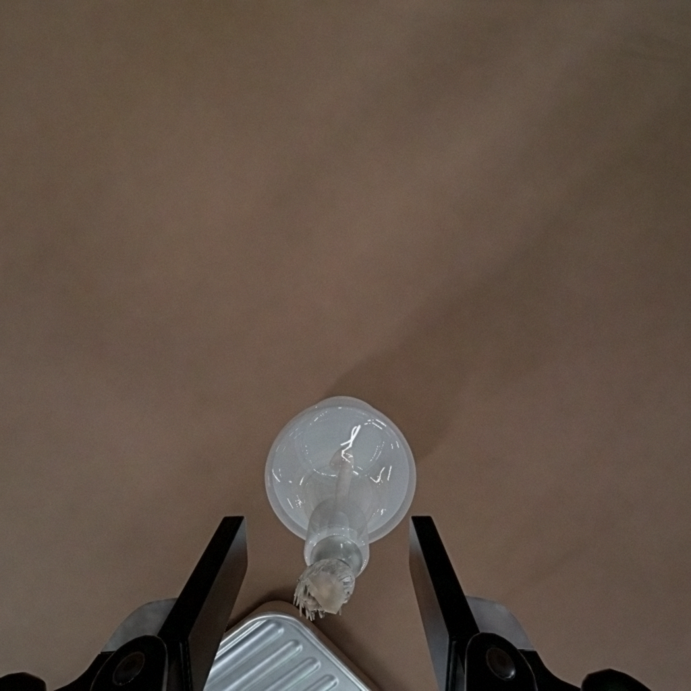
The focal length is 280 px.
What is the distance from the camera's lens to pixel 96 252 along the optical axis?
0.174 meters

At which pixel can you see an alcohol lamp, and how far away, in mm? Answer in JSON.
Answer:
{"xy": [341, 464], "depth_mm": 126}

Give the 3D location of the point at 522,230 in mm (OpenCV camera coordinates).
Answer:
(107, -70, 169)

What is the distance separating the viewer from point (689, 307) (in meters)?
0.174

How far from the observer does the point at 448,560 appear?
0.079 meters

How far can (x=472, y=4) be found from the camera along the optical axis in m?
0.154

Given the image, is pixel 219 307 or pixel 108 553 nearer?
pixel 219 307

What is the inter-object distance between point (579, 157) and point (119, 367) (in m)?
0.311

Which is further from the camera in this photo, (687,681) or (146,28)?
(687,681)

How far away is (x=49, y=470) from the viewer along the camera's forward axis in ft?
0.639

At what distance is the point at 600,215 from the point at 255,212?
20.7cm

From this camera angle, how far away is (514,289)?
174 millimetres

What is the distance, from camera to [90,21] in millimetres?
157

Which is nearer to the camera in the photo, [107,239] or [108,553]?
[107,239]

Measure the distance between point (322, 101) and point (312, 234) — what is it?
73mm

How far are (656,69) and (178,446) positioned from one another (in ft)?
1.200

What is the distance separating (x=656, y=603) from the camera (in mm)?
203

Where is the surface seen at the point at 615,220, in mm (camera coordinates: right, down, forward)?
(162, -75, 168)
